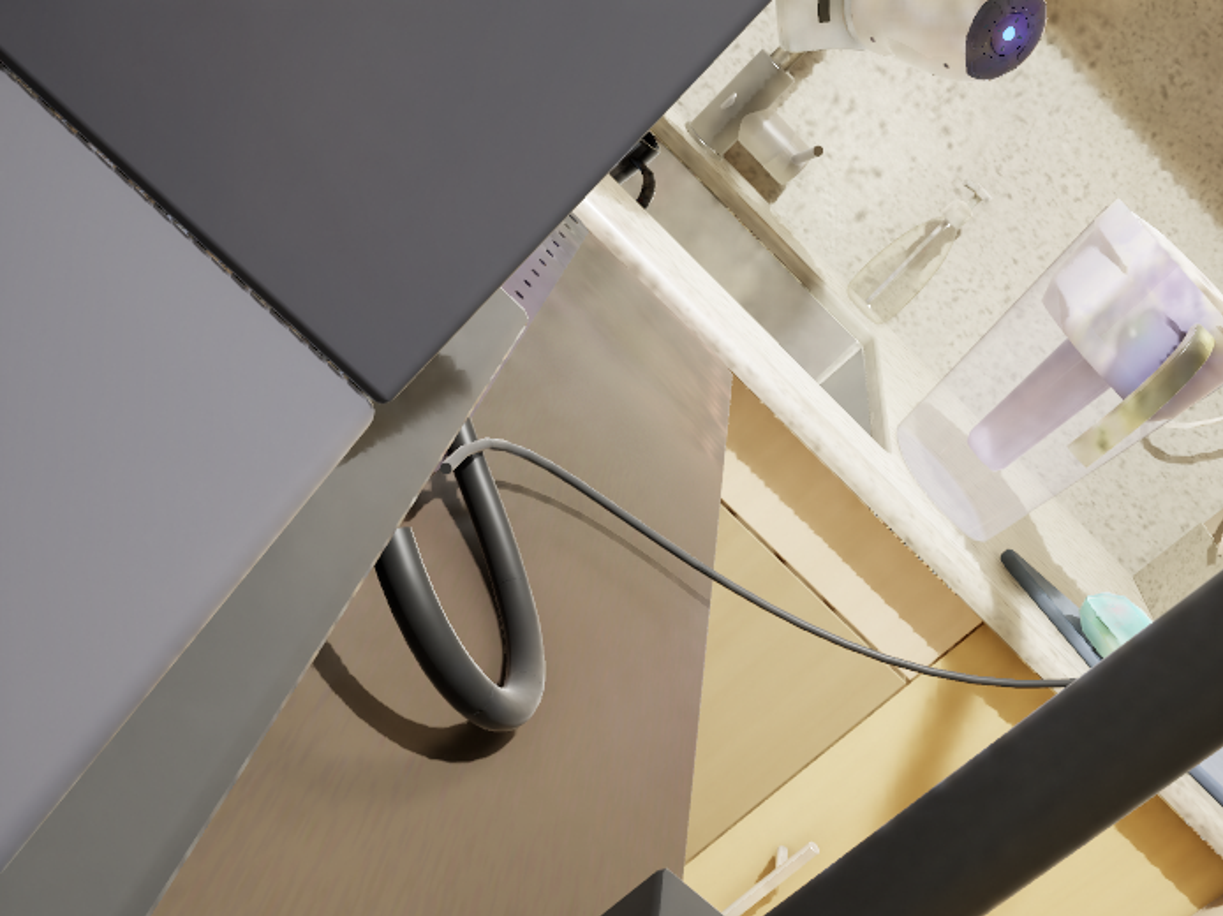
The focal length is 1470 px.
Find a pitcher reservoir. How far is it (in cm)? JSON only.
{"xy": [1137, 321], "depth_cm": 105.6}
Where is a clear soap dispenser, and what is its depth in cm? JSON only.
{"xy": [894, 291], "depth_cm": 155.6}
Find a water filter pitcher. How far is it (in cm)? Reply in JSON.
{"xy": [1007, 393], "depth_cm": 112.8}
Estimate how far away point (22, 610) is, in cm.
18.4
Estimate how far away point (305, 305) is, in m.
0.292
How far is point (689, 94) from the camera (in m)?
1.583
